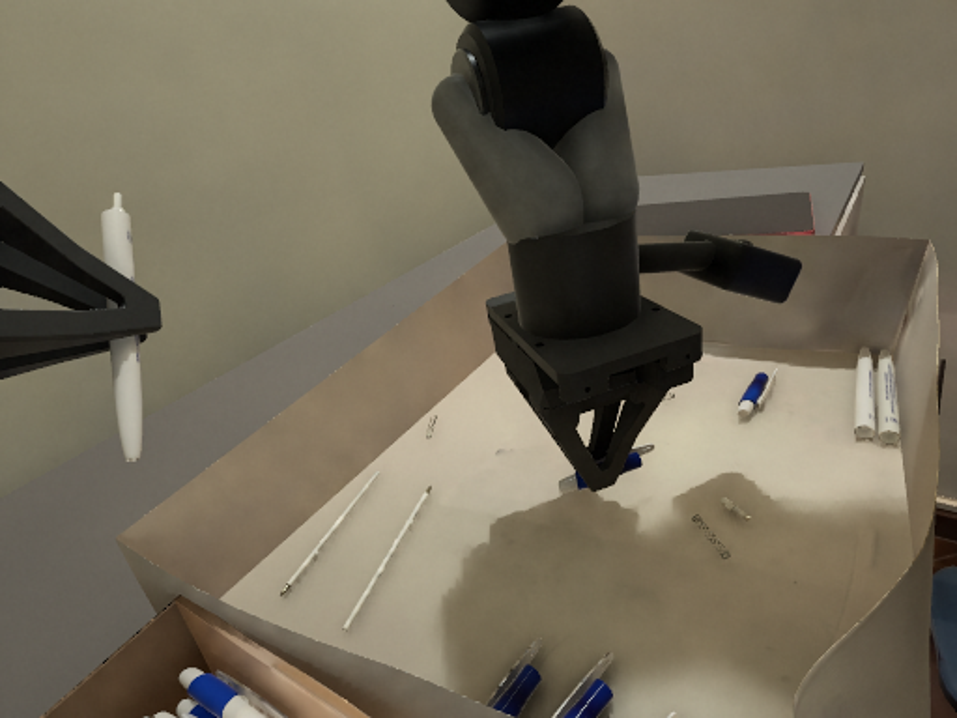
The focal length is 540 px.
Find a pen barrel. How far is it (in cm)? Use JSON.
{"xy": [866, 423], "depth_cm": 32.1}
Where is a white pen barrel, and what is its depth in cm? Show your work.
Location: (124, 374)
Edges: (124, 338), (131, 461)
Apparent span = sqrt((131 - 124)**2 + (461 - 338)**2) = 123 px
Real span ~ 4.7 cm
Depth = focal length * real span / apparent span = 540 * 4.7 / 123 = 20.6 cm
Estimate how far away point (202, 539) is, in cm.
30.3
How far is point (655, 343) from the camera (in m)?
0.215
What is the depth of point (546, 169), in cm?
21.2
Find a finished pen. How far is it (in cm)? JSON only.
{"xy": [225, 702], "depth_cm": 21.3}
